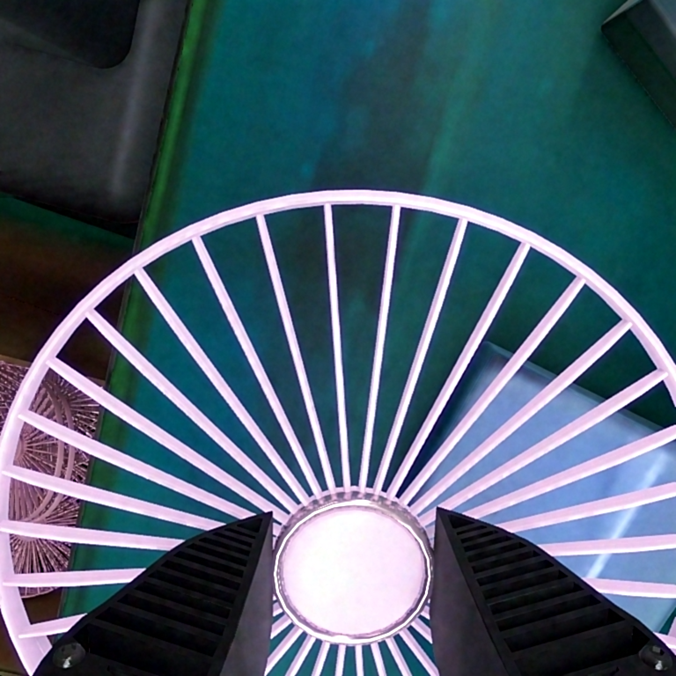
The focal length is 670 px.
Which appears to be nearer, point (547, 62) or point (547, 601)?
point (547, 601)

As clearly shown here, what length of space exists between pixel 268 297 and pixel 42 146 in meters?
0.581

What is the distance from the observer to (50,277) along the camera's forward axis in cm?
60.7

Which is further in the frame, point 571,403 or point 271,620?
point 571,403

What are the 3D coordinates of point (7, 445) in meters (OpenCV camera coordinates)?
(-0.061, 0.020, 0.125)

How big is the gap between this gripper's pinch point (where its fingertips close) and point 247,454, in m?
0.090

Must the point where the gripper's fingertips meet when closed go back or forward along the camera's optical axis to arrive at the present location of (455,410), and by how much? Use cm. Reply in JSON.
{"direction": "forward", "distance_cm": 6.5}

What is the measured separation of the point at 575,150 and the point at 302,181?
0.079 metres

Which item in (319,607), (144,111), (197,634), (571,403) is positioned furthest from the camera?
(144,111)

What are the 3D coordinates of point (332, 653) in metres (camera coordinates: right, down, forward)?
(-0.002, 0.108, 0.229)

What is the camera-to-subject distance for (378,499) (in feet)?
0.406

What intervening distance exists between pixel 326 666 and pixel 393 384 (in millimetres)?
103

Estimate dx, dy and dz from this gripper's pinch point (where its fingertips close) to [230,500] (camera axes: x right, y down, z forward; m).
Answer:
(-0.038, 0.008, 0.088)

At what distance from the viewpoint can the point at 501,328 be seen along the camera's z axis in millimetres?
205

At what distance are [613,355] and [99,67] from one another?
0.612m

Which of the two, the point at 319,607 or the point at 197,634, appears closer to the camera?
the point at 197,634

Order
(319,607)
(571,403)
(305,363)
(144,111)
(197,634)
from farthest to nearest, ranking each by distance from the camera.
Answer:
1. (144,111)
2. (305,363)
3. (571,403)
4. (319,607)
5. (197,634)

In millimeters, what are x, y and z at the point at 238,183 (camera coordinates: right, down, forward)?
(-29, -45, 196)

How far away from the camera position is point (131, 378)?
208mm

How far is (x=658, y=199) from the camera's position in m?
0.197

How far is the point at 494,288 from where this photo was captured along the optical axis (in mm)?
202

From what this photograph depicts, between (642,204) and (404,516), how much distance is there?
0.128 metres

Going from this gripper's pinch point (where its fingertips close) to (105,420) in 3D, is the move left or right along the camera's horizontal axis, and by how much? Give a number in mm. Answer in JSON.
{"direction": "left", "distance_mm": 76}

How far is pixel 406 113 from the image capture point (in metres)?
0.191

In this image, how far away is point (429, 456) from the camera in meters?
0.198

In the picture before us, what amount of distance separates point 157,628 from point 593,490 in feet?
0.438

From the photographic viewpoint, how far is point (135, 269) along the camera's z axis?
0.117 m
